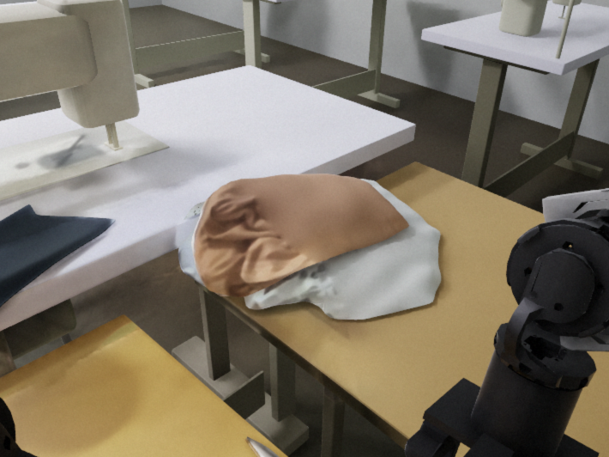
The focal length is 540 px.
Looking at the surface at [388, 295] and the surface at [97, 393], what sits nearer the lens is the surface at [97, 393].
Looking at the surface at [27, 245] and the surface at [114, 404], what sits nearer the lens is the surface at [114, 404].
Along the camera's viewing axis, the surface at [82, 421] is 62 cm out.
